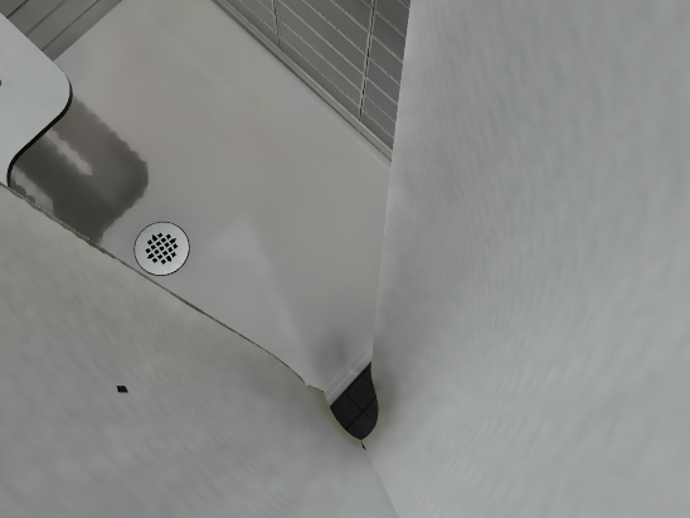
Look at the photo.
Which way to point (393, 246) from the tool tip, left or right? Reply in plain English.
Right, judging by the image.
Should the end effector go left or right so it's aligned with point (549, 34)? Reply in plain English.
For point (549, 34), it's right.
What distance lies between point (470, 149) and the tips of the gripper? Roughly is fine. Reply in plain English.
About 0.06 m straight-line.
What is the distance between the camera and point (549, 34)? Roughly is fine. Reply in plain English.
That's 0.11 m.
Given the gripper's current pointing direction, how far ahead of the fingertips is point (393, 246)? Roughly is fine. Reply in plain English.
That'd be 0.19 m.
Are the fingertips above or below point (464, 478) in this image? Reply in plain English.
The fingertips appear above point (464, 478) in the image.
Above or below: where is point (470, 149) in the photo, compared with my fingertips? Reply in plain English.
Point (470, 149) appears above the fingertips in the photo.
